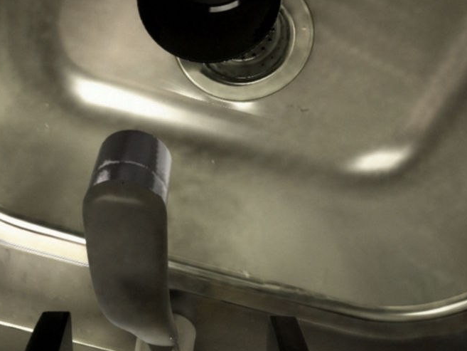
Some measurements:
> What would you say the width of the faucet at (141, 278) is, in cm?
That'd be about 2.4 cm.
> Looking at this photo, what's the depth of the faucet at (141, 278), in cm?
Its depth is about 15.3 cm.
